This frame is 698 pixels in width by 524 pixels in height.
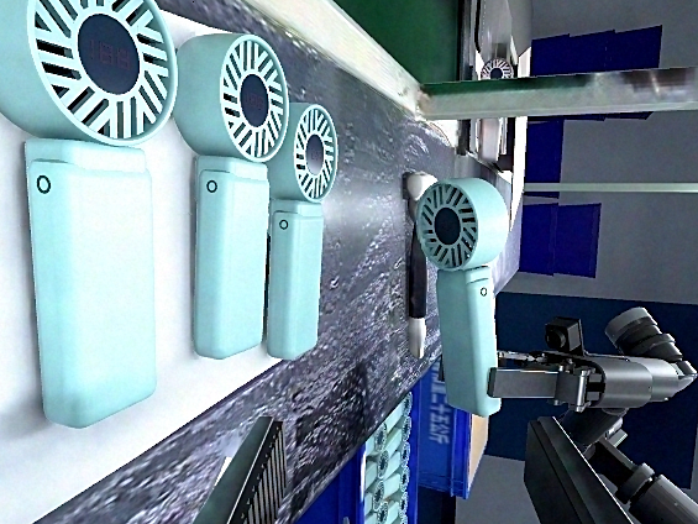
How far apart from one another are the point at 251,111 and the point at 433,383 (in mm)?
1338

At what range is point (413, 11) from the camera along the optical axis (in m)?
0.672

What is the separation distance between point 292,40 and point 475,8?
2.438ft

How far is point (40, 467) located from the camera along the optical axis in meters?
0.210

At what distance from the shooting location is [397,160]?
0.627 meters

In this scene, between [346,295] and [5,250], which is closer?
[5,250]

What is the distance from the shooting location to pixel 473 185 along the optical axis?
342mm

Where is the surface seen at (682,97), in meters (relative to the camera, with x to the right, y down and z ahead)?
(0.396, -0.196, 0.570)

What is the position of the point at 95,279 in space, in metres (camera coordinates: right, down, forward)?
(-0.096, 0.007, 0.200)

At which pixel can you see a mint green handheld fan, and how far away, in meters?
[460, 304], 0.356 meters

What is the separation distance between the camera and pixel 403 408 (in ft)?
4.110

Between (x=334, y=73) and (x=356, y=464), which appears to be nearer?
(x=334, y=73)

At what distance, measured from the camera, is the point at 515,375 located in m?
0.357

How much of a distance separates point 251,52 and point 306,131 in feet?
0.224

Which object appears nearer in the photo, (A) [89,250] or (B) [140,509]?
(A) [89,250]

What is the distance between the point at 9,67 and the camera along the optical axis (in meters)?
0.174

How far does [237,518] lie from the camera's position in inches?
4.04

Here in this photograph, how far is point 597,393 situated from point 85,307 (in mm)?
381
